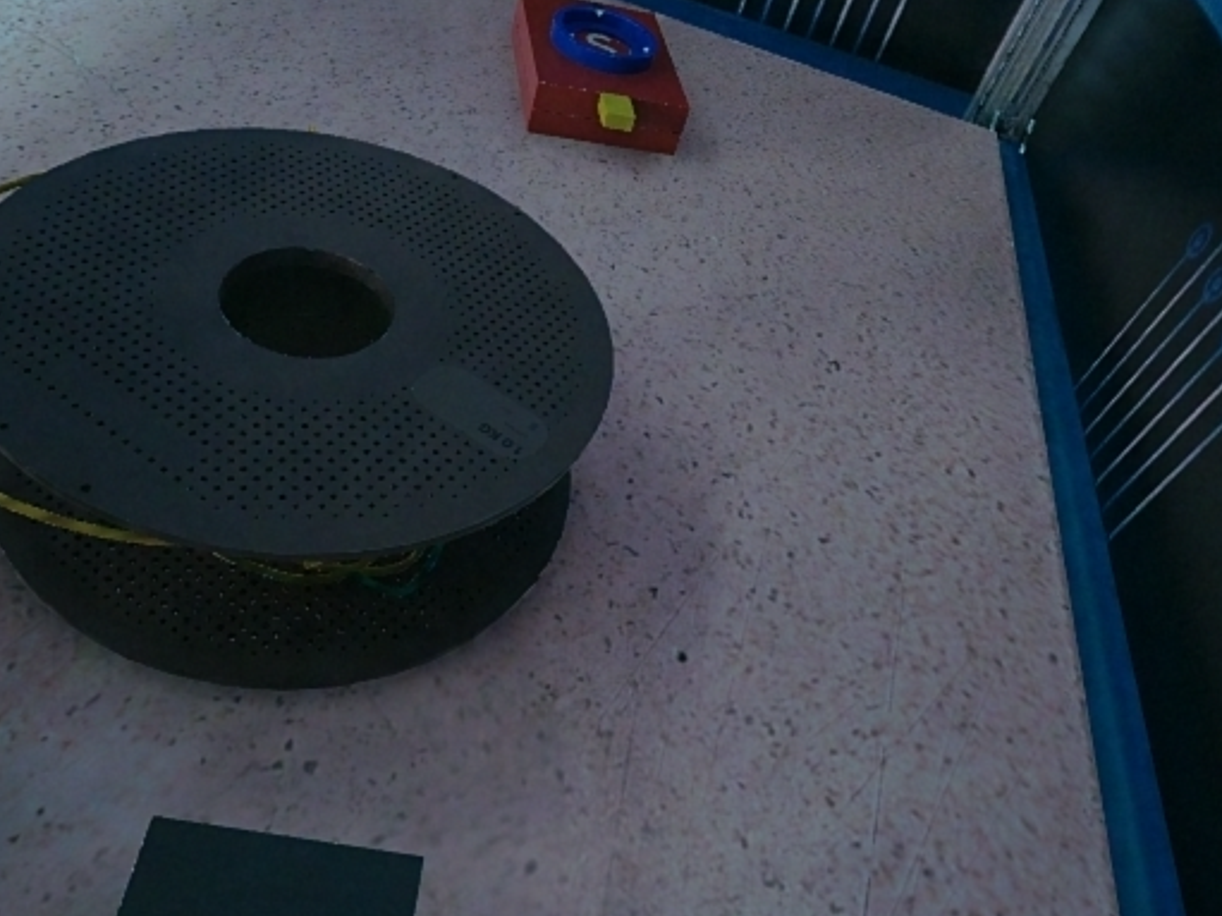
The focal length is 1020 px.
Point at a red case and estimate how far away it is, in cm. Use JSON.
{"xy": [551, 75], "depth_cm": 54.9}
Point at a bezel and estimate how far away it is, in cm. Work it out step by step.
Location: (596, 20)
Edge pixels: (552, 22), (654, 56)
Apparent span = sqrt((654 - 552)^2 + (56 - 22)^2) = 108 px
Physical span ≈ 6.0 cm
Distance = focal length * physical span / apparent span = 1020 * 6.0 / 108 = 56.7 cm
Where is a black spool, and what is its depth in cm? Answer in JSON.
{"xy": [84, 316], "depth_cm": 29.5}
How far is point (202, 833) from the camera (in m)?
0.16
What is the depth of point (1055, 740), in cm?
36.6
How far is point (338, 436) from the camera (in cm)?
28.8
